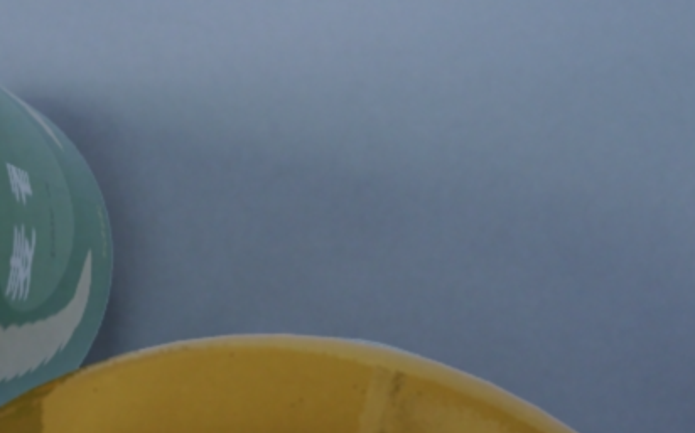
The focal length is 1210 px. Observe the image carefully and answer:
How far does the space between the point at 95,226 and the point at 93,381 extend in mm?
134

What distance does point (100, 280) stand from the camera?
205 mm

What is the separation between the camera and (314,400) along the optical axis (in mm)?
68

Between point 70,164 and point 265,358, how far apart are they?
0.134 metres

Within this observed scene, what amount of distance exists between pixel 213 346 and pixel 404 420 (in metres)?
0.013

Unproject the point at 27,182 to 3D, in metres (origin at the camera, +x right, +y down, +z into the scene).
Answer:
(-0.043, -0.005, 0.163)

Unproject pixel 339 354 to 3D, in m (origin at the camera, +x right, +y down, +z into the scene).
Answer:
(0.000, 0.008, 0.072)

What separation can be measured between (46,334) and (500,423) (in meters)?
0.122

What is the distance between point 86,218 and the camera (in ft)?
0.644

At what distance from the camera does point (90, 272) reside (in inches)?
7.76

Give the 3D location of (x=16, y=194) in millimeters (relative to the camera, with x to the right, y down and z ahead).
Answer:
(-43, -3, 156)

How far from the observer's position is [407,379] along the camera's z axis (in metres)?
0.071

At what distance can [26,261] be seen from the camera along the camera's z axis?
160 millimetres

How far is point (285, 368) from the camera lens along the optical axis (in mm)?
70

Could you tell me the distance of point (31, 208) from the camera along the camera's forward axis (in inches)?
6.40

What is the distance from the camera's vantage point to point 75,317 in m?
0.193
